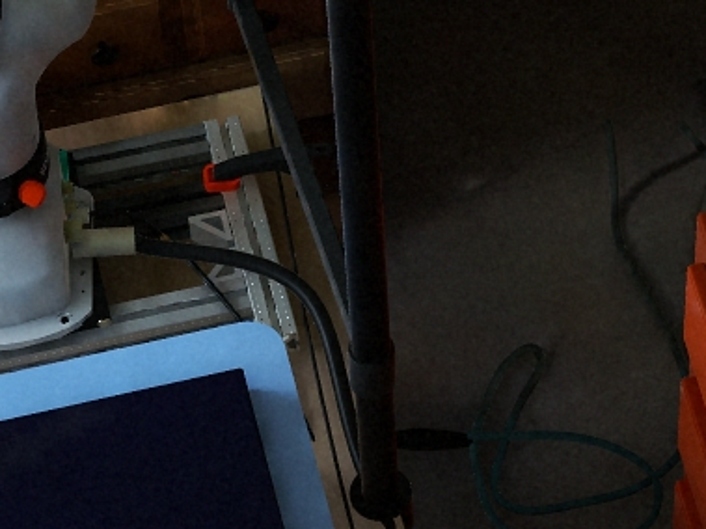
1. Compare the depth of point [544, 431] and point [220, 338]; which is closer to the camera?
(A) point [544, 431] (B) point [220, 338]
B
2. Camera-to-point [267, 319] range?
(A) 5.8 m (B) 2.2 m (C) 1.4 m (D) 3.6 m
D
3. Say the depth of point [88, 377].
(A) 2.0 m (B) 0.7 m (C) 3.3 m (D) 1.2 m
C
